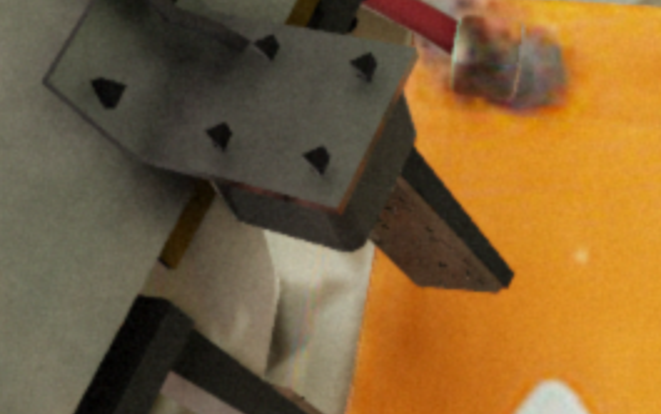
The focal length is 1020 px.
**Question:** quick q: the spot at pixel 557,198 farther from cam than the spot at pixel 123,130?
**Answer:** Yes.

**Question:** Give me the direct distance from the spot at pixel 502,1 to the spot at pixel 123,130.
**Answer:** Around 284 mm.

**Question:** what depth is the spot at pixel 502,1 at
**Answer:** About 409 mm from the camera.

**Question:** delta depth the spot at pixel 619,367 vs the spot at pixel 106,66?
**Answer:** Roughly 187 mm.

